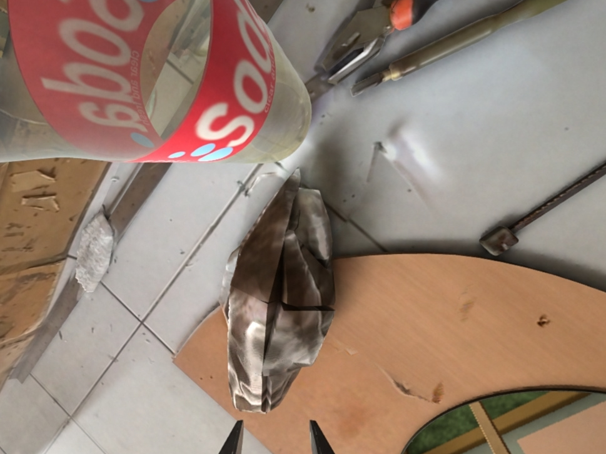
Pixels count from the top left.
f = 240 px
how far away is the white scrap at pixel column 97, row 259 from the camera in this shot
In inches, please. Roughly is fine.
Roughly 12 inches
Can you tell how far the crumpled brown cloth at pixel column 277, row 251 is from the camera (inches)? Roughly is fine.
Roughly 8 inches
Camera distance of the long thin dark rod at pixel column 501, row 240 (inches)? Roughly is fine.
Roughly 9 inches
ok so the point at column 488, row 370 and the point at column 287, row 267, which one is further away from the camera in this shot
The point at column 488, row 370
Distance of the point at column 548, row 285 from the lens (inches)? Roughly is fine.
Roughly 9 inches
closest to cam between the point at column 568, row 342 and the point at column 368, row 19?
The point at column 368, row 19
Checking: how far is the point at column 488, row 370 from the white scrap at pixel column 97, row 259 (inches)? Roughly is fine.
Roughly 19 inches
